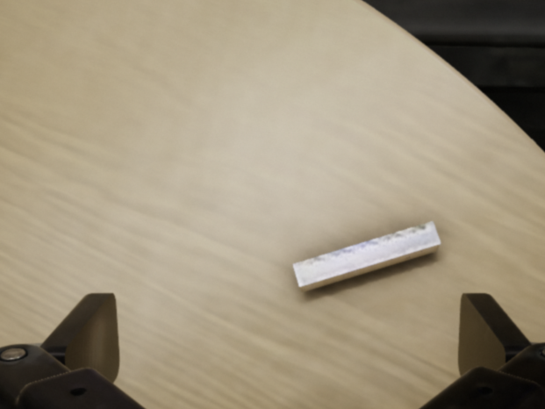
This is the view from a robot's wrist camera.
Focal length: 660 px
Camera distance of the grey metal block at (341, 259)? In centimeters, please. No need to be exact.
It's about 26 centimeters away.
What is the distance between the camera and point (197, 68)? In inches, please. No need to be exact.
Approximately 12 inches.
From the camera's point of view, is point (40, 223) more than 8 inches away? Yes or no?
Yes
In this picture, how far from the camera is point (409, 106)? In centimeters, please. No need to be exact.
Depth: 29 centimeters.
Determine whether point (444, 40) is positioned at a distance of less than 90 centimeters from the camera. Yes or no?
Yes
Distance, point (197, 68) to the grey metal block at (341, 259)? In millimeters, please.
Estimated: 112 millimeters.
